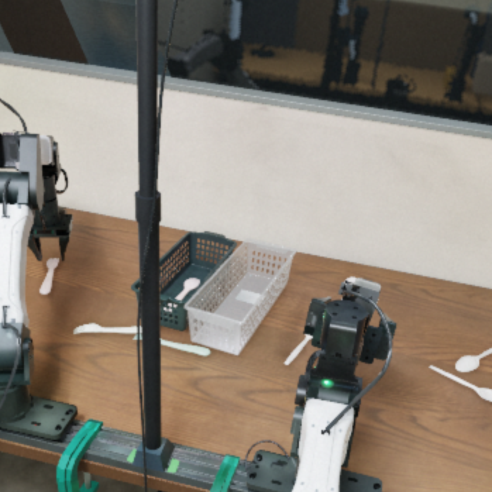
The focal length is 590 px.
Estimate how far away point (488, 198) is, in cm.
139.3
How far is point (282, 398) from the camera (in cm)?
109.7
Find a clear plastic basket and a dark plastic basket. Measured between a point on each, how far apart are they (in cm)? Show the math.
Clear plastic basket: pixel (230, 320), depth ≈ 112.6 cm
Dark plastic basket: pixel (188, 271), depth ≈ 142.5 cm
Gap across the image ≈ 16.9 cm
Depth gap = 142.5 − 112.6 = 29.9 cm
Total distance = √(gap across the image² + depth gap²) = √(16.9² + 29.9²) = 34.3 cm
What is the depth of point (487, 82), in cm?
129.5
